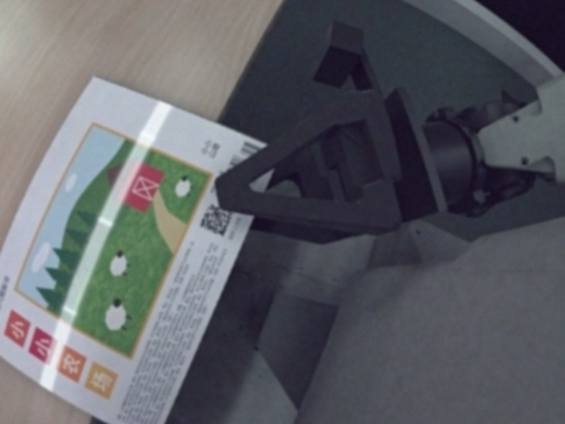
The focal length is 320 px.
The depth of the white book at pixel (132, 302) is 0.145 metres.
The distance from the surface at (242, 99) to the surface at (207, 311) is 0.833 metres.
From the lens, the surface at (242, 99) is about 0.892 metres away.
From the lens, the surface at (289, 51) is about 0.961 metres away.
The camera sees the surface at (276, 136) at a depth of 0.890 metres.
